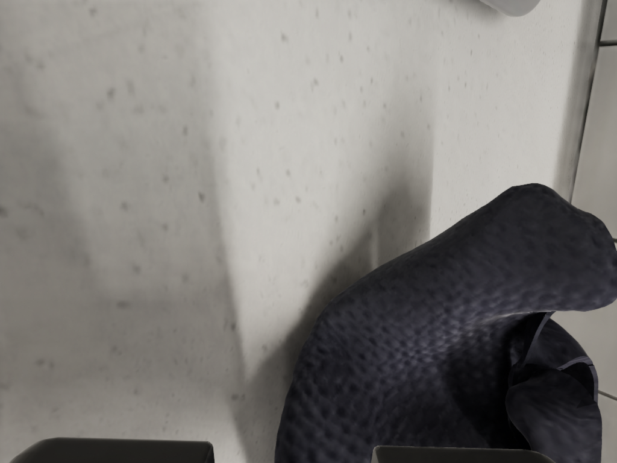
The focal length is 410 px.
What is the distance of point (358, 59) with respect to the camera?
0.552ft

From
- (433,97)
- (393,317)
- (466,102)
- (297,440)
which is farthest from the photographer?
(466,102)

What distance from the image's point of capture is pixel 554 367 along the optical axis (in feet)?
0.494

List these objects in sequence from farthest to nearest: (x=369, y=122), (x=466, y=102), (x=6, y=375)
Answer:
(x=466, y=102) → (x=369, y=122) → (x=6, y=375)

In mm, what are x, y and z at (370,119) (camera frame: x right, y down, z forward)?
(28, -50, 182)

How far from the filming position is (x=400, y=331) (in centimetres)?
14.9

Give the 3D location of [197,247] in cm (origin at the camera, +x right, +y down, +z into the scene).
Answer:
(-3.6, 0.5, 13.3)

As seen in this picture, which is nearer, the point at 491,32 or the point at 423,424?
the point at 423,424

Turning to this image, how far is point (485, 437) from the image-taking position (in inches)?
5.74

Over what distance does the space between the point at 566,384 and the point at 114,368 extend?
0.477ft

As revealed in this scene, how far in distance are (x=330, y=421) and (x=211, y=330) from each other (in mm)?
51

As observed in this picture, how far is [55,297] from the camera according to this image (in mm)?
106

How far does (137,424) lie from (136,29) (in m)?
0.118

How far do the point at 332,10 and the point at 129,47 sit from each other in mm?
80

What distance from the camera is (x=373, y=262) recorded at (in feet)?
0.690

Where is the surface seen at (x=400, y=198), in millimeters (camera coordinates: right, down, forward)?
(48, -17, 215)

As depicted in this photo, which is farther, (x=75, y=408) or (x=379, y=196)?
(x=379, y=196)

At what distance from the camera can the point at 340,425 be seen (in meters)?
0.133

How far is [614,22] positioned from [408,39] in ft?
1.119

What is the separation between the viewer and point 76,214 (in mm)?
105

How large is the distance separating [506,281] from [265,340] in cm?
9.3

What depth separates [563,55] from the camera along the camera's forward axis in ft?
1.145

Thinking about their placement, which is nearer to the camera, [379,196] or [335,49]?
[335,49]
